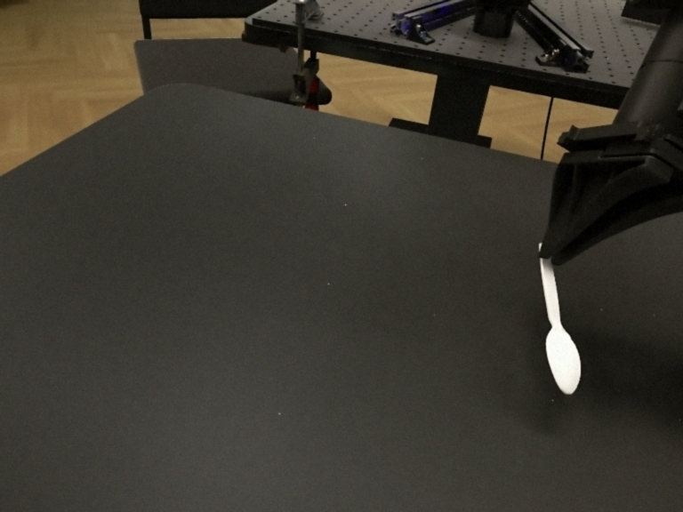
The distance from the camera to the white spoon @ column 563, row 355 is 39.1 centimetres.
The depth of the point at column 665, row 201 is 39.5 centimetres.
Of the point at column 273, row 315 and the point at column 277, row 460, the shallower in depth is the point at column 277, row 460.
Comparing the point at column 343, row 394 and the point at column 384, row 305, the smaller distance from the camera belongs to the point at column 343, row 394.
